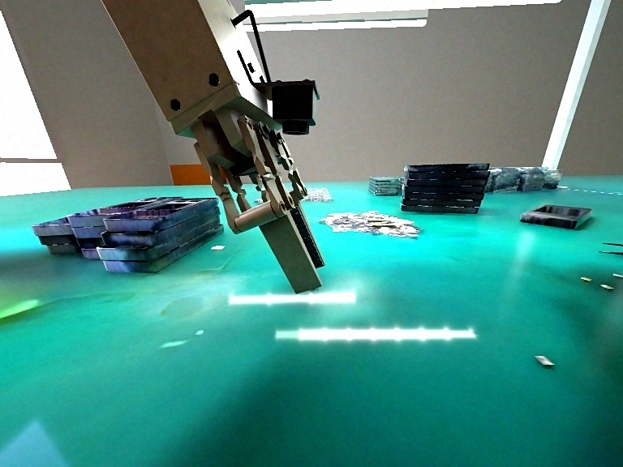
Question: What's the depth of the stack housing seen at [135, 254] in this frame?
Answer: 18.7 cm

Question: What's the camera's distance to the point at [433, 207]?
Answer: 39.4 cm

Question: What is the depth value of the point at [571, 459]?
Answer: 6.6 cm

Question: Identify the one closer to the camera: the point at [85, 324] or the point at [182, 364].
Answer: the point at [182, 364]

Question: how far the stack housing seen at [135, 254] from the point at [571, 459]
Answer: 27.4 cm

Question: The point at [312, 359] — depth?
Answer: 10.3 cm

Question: Estimate how far from the lens the point at [45, 246] is.
Answer: 27.0 cm

